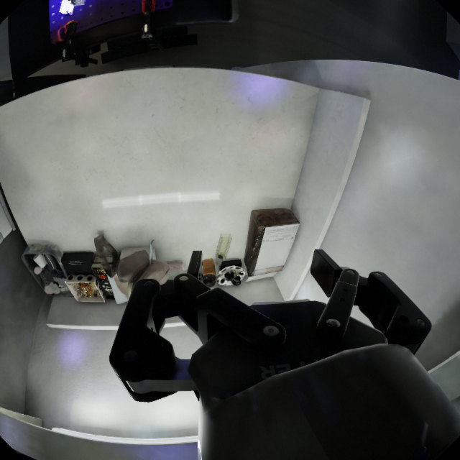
Would the hand remain short of the gray cloth bag located at x=146, y=269 following a 10 cm forward move along its axis? Yes or no?
Yes.

does the tool need to go right to center on the gray cloth bag located at x=146, y=269
Yes or no?
No.

need to line the fingers up with the dark brown box located at x=288, y=213, which way, left or right?
Right.

Tell the distance of the fingers tips to the surface at x=456, y=157.
30.6 cm.

How far must the end effector move forward until its tips are level with the dark brown box located at x=288, y=213?
39.9 cm.

What's the approach-axis offset to the surface at x=149, y=105 from the fingertips?
26.3 cm.

